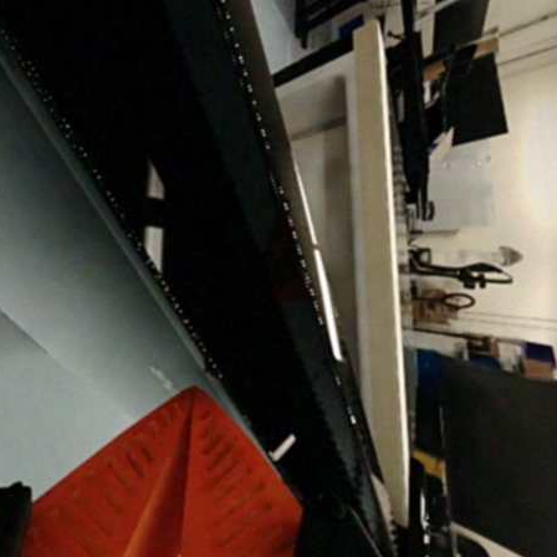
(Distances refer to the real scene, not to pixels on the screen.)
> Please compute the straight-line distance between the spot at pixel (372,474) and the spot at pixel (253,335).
The spot at pixel (372,474) and the spot at pixel (253,335) sit about 3.1 inches from each other.
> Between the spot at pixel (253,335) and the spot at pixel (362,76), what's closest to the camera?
Of the spot at pixel (253,335) and the spot at pixel (362,76), the lower depth value goes to the spot at pixel (253,335).
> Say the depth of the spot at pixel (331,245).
Along the camera's viewing axis, the spot at pixel (331,245) is 12.9 inches out.
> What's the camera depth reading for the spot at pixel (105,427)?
Seen from the camera, the spot at pixel (105,427) lies at a depth of 31.0 inches.
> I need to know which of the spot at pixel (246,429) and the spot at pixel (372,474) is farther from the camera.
Between the spot at pixel (246,429) and the spot at pixel (372,474), the one lying at greater depth is the spot at pixel (372,474).
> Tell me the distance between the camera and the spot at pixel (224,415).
The image puts the spot at pixel (224,415) at a depth of 2.4 inches.
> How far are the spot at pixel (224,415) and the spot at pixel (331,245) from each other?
The estimated distance from the spot at pixel (331,245) to the spot at pixel (224,415) is 11.4 inches.
